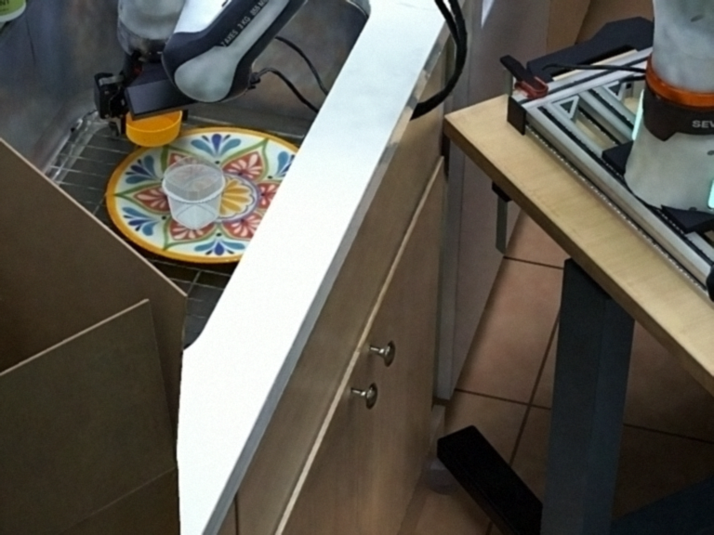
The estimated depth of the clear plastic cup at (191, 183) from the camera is 7.8 ft.
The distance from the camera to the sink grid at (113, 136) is 8.3 ft.
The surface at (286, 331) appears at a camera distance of 6.2 ft.
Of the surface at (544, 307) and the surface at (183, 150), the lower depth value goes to the surface at (183, 150).
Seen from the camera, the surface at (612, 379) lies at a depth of 8.0 ft.
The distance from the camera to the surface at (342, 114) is 7.1 ft.
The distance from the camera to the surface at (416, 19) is 7.6 ft.
